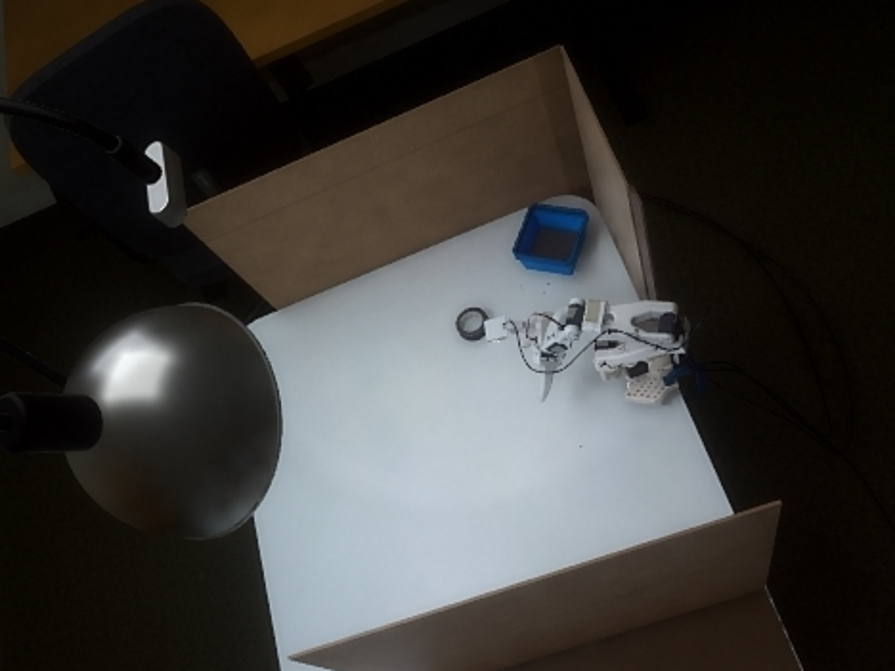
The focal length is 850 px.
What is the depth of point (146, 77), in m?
1.566
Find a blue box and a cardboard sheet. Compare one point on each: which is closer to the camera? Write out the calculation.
Blue box: pixel (549, 226), depth: about 154.8 cm
Cardboard sheet: pixel (603, 670), depth: about 124.0 cm
Depths: 124.0 < 154.8
Closer: cardboard sheet
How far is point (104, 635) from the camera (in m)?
2.323
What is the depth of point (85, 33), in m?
2.116
